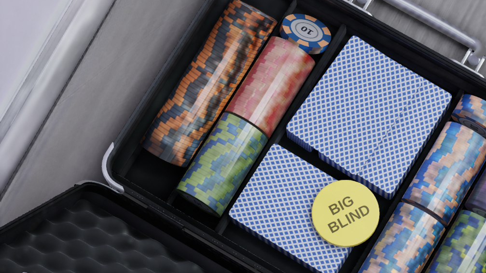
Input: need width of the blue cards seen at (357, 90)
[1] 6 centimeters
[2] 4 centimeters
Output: [1]
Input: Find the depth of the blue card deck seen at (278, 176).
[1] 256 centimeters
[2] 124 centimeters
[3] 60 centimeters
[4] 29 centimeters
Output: [2]
